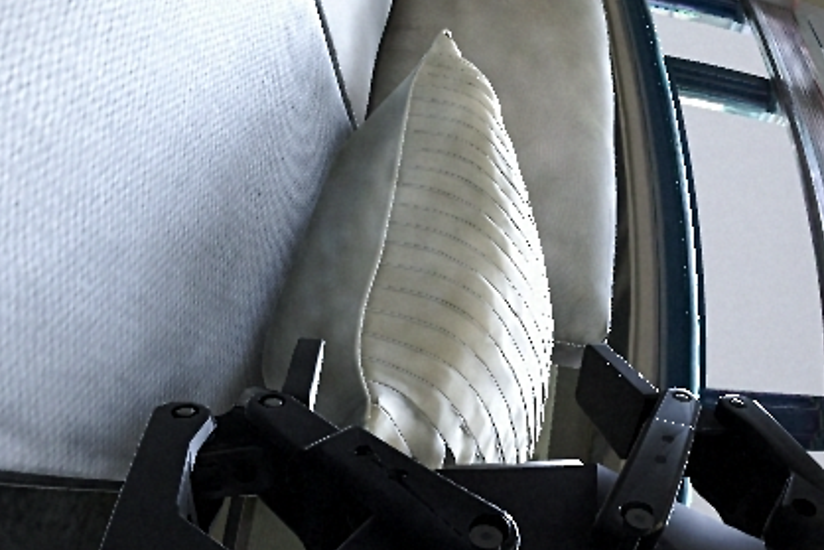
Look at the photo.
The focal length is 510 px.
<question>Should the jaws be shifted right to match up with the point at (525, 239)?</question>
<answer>Yes.</answer>
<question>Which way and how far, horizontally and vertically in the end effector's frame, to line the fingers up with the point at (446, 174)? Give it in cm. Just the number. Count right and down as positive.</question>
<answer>(1.3, -4.9)</answer>
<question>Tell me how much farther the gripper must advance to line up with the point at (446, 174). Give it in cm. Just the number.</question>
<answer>9.5</answer>
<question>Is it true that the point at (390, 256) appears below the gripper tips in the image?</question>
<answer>No.</answer>
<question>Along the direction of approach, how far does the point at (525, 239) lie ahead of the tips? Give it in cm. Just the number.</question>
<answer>9.2</answer>
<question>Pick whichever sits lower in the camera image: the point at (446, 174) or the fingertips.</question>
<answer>The fingertips.</answer>
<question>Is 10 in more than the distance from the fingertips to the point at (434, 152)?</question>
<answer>Yes.</answer>
